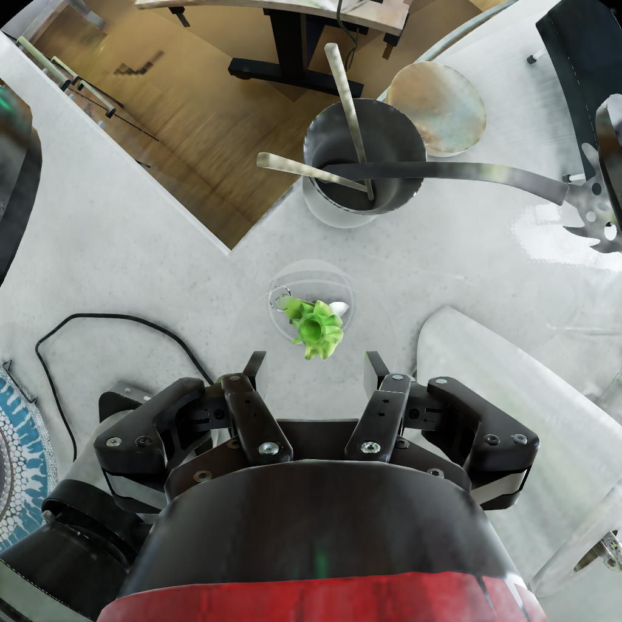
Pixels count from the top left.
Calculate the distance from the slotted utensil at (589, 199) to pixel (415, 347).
roughly 29.1 centimeters
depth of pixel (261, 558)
roughly 2.6 centimeters
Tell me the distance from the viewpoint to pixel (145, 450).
roughly 7.4 centimeters
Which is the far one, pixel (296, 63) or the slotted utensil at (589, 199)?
pixel (296, 63)
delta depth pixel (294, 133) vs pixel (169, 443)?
roughly 103.4 centimeters
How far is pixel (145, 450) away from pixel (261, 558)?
roughly 6.5 centimeters
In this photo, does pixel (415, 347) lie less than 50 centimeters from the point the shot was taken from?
yes
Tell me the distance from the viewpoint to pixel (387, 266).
roughly 35.0 centimeters
